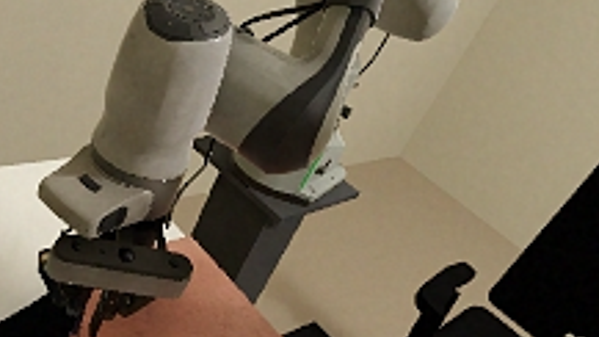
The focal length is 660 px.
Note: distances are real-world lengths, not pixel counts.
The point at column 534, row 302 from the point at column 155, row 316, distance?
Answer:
1153 millimeters
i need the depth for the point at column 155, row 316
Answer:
764 millimeters
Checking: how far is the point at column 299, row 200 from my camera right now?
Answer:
1104 millimeters
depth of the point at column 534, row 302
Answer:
1669 millimeters
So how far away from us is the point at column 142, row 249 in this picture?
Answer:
537 millimeters
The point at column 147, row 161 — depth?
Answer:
523 millimeters
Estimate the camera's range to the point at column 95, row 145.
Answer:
533 millimeters
